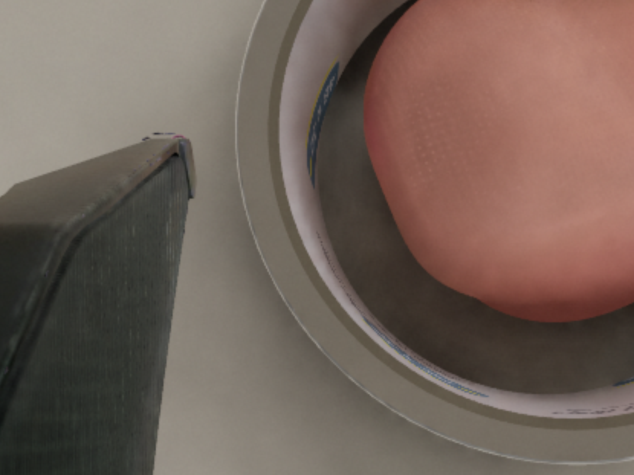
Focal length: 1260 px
- Do you think the spot at 54,138 or the spot at 167,145 is closer to the camera?
= spot at 167,145
- For this image, determine the depth of the spot at 81,135. (in centimetres) Digits only.
= 22.2
- Next, the distance between the spot at 242,20 and the pink peach at 593,196. (in centimetres) Digits only.
= 8.7
- How far from the camera would you say the pink peach at 593,196 is in centimetres? Digits only.
= 15.6
- Need the camera-distance difference: the spot at 242,20 minus the spot at 156,280. (in centimetres) Digits only.
= 12.6
